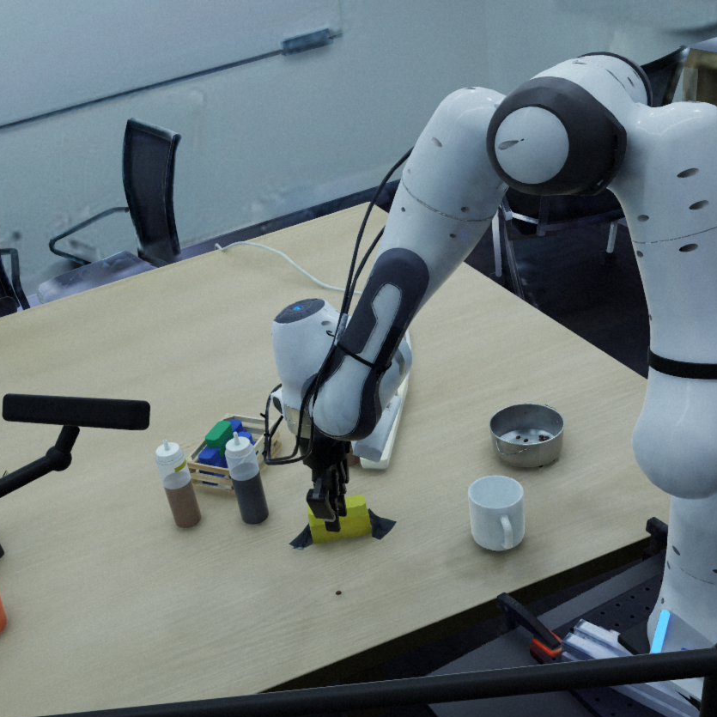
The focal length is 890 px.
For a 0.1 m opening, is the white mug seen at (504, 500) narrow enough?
Yep
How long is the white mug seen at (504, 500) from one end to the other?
At its longest, the white mug seen at (504, 500) measures roughly 0.1 m.
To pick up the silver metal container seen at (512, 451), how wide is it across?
The physical width of the silver metal container seen at (512, 451) comes out to 0.1 m.
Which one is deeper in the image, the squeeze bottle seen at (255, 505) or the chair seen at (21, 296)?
Looking at the chair seen at (21, 296) and the squeeze bottle seen at (255, 505), the one further back is the chair.
